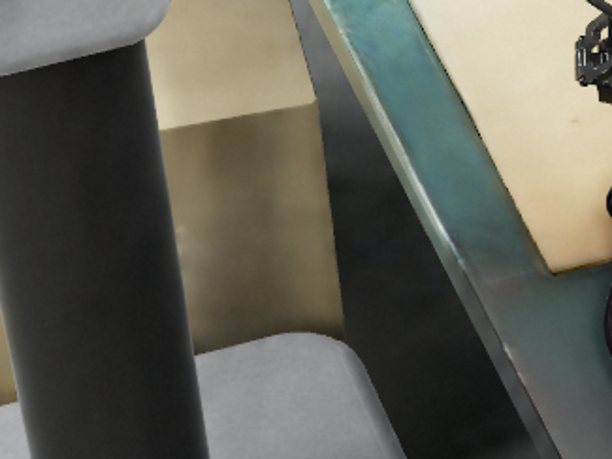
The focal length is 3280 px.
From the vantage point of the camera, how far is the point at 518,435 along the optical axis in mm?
2942

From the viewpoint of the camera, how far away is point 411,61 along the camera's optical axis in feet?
6.996

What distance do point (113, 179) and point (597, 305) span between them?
393 mm

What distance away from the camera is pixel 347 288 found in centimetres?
312.0

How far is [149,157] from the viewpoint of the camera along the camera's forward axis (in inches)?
86.43

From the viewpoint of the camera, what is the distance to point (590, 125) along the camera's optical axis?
80.98 inches

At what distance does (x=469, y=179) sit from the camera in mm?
2032

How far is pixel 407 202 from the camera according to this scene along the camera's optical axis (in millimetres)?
3212

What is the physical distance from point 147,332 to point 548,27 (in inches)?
14.06

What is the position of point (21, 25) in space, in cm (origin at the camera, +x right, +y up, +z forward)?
(-17.6, 12.7, 203.0)

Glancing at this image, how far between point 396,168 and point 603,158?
14.0 centimetres

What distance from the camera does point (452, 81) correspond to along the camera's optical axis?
2.105 metres

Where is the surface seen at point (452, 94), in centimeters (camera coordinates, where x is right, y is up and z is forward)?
(9.4, 8.6, 210.0)

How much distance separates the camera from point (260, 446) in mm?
2578

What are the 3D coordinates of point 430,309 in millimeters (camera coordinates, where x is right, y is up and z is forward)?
(117, -75, 3086)

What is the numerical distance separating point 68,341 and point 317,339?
0.457 meters
